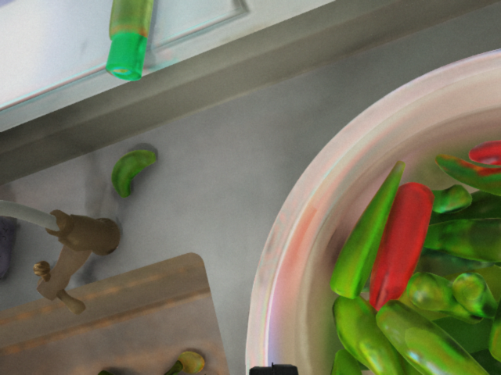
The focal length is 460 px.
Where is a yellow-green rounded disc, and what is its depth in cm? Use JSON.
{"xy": [195, 363], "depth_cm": 51.7}
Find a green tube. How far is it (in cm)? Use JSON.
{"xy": [123, 21], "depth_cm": 28.3}
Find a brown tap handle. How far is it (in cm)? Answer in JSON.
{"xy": [77, 306], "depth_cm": 32.8}
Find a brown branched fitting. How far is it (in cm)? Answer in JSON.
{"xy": [106, 235], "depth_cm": 34.5}
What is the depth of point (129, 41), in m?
0.282
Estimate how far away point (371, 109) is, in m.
0.223
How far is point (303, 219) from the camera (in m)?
0.224
